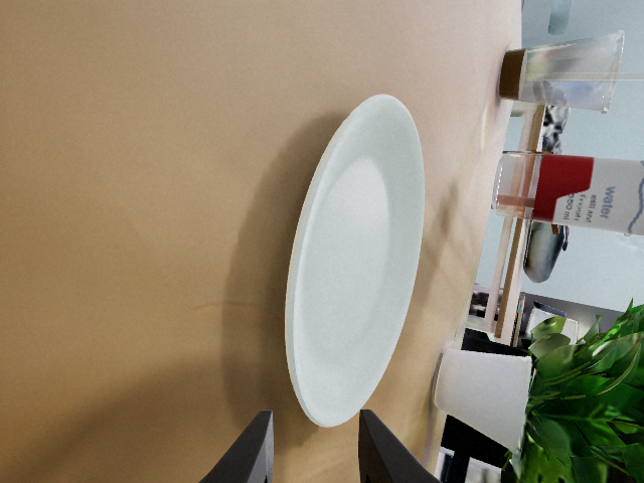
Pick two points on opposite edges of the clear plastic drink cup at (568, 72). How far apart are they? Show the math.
True span ~ 8.1 cm
Edges: (563, 41), (575, 108)
Span in the image = sqrt((575 - 563)**2 + (108 - 41)**2) = 68 px
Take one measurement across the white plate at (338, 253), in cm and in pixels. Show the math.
True span ~ 14.3 cm
Edges: (321, 426), (387, 94)
Span in the image = sqrt((387 - 321)**2 + (426 - 94)**2) = 338 px
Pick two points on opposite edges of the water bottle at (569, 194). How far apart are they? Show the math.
True span ~ 6.1 cm
Edges: (567, 225), (572, 155)
Span in the image = sqrt((572 - 567)**2 + (225 - 155)**2) = 70 px
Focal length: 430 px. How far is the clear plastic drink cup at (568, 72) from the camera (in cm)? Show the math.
Depth = focal length * true span / span in the image = 430 * 8.1 / 68 = 51.2 cm
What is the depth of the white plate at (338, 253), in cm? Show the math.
Depth = focal length * true span / span in the image = 430 * 14.3 / 338 = 18.2 cm
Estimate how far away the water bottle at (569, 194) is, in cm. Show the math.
Depth = focal length * true span / span in the image = 430 * 6.1 / 70 = 37.5 cm
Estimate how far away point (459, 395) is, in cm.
45.8
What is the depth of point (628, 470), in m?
0.36
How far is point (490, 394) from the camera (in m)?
0.44
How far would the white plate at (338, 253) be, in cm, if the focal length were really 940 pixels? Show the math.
Depth = focal length * true span / span in the image = 940 * 14.3 / 338 = 39.8 cm
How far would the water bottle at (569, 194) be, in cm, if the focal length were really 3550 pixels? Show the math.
Depth = focal length * true span / span in the image = 3550 * 6.1 / 70 = 309.4 cm
